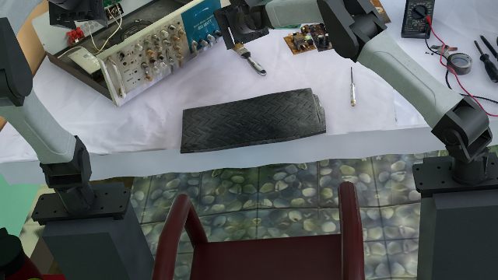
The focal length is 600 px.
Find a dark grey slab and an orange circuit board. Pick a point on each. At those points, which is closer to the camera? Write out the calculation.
Dark grey slab: pixel (290, 118), depth ~ 134.1 cm
Orange circuit board: pixel (297, 39), depth ~ 155.9 cm
Depths: 134.1 < 155.9
Closer to the camera: dark grey slab
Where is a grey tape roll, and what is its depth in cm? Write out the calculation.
Location: (459, 70)
Edges: (446, 64), (472, 64)
Apparent size = 472 - 446 = 26 px
Actual size ~ 5.7 cm
Depth = focal length * actual size / apparent size = 600 * 5.7 / 26 = 131.5 cm
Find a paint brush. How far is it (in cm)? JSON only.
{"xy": [247, 56], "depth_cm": 156.5}
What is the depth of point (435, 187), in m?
1.121
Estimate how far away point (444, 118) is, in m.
1.059
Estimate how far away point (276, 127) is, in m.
1.319
